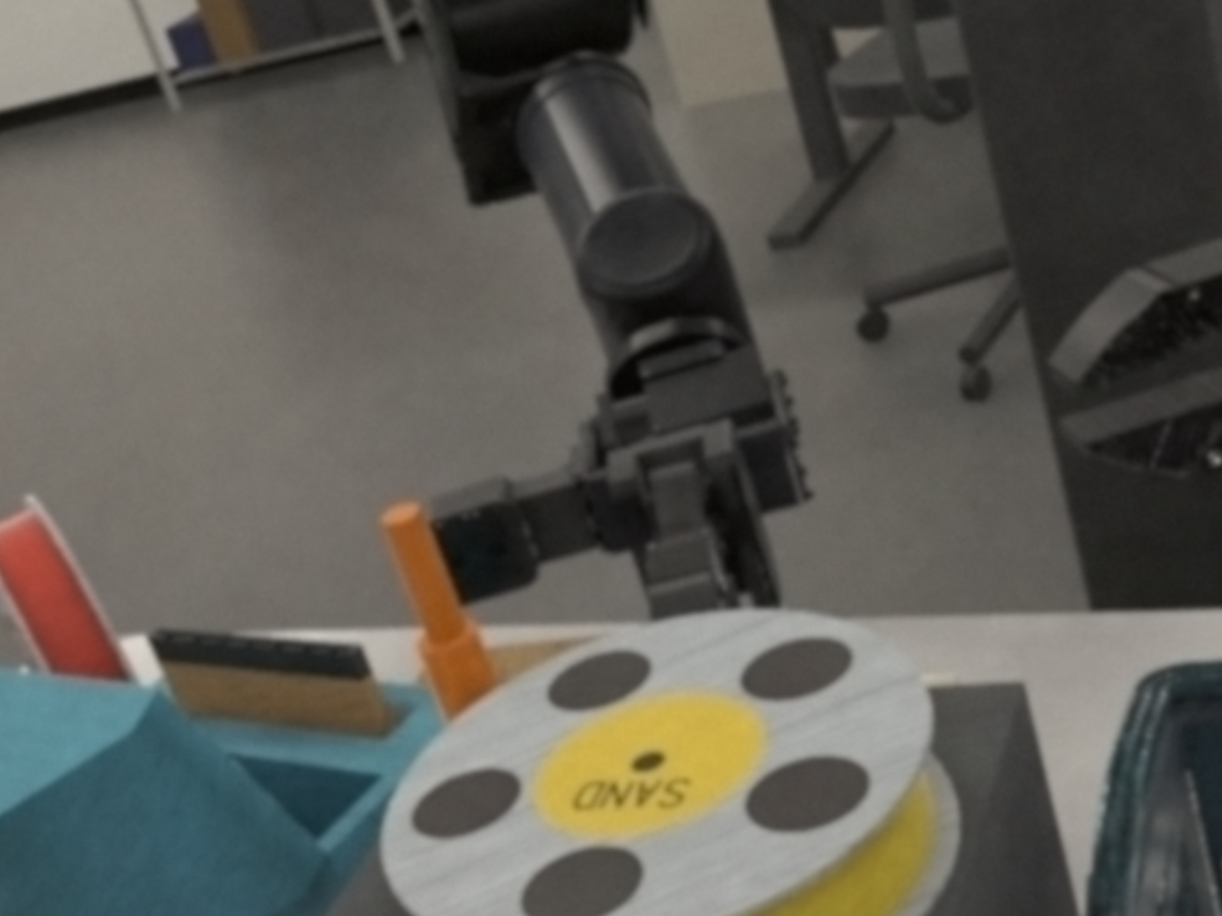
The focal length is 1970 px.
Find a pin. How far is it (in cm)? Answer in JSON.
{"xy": [430, 599], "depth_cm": 68.3}
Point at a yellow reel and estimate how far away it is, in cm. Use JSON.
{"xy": [562, 805], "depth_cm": 58.6}
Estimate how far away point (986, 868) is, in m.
0.583
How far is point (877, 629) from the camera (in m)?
1.014
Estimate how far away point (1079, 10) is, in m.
1.187
